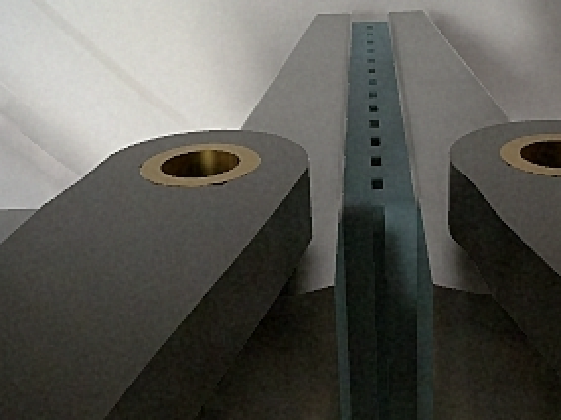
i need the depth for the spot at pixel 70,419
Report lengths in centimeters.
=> 2.4
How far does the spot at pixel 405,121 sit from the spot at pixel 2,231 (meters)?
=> 0.032
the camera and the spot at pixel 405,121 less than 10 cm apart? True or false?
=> true
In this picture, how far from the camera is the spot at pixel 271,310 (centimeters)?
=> 3.9
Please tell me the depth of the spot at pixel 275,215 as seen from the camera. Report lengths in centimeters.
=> 3.6
